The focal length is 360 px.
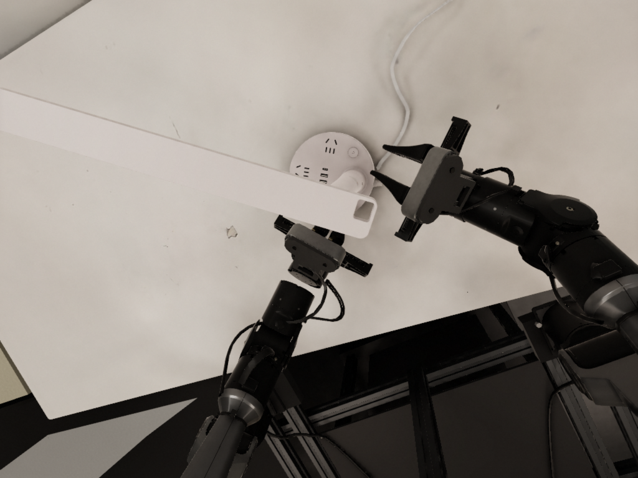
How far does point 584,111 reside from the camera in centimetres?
52.9

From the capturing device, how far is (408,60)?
0.55 m

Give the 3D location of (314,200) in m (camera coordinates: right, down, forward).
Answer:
(-0.003, -0.032, 0.295)

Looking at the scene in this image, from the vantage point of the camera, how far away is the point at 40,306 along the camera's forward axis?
0.79m

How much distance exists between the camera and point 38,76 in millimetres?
662

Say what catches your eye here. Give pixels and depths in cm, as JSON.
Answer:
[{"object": "white power cord", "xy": [402, 100], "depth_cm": 54.5}, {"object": "white desk lamp", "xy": [336, 168], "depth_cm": 57.8}]

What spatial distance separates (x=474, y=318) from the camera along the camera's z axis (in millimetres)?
1109

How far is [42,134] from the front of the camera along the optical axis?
0.30m

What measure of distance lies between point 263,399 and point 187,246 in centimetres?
37.1

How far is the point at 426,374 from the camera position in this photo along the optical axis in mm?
716

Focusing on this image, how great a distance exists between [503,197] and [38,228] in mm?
860

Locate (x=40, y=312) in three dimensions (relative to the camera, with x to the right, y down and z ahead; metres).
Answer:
(-0.620, 0.164, 0.791)

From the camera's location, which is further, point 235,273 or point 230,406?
point 235,273

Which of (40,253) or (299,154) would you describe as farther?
(40,253)

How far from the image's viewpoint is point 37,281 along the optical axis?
0.77 meters

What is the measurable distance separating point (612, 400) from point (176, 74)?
79.2 cm

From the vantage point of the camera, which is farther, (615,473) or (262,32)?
(615,473)

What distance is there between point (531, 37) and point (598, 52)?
0.309 ft
